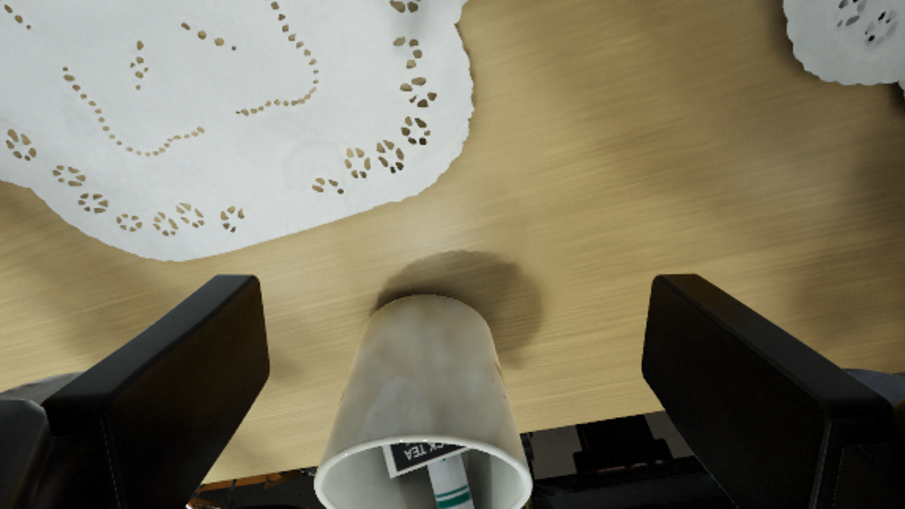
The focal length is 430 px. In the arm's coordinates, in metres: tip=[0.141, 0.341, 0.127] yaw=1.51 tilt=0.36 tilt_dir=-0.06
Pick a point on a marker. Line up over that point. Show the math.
Marker: at (448, 482)
Going straight down, the gripper lands at: (447, 117)
Error right in the picture ≈ -0.001 m
Error up in the picture ≈ -0.154 m
Picture right, in the arm's axes = (cos(yaw), sin(yaw)) = (cos(1.51), sin(1.51)) = (0.061, 0.998)
Picture up, in the arm's axes = (-sin(yaw), cos(yaw)) = (-0.998, 0.061)
Move = error right · picture right + error up · picture up = -0.001 · (0.061, 0.998) + (-0.154) · (-0.998, 0.061) = (0.154, -0.010) m
Goal = tip + move = (0.141, 0.341) + (0.154, -0.010) = (0.295, 0.331) m
Distance to move = √(0.154² + (-0.010)²) = 0.154 m
Already lined up (within 0.02 m)? 0.154 ≥ 0.02, so no
